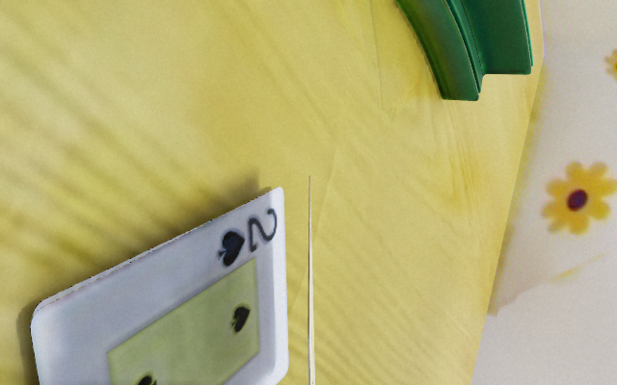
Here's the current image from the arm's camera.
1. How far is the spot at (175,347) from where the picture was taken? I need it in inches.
around 5.9 inches
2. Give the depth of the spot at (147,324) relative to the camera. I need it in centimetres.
around 13.9 centimetres
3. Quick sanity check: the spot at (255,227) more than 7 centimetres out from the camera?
yep
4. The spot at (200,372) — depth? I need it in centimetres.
around 15.9 centimetres
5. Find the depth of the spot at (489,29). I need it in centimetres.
around 27.9 centimetres
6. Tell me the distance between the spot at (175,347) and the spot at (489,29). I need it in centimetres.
around 20.3 centimetres
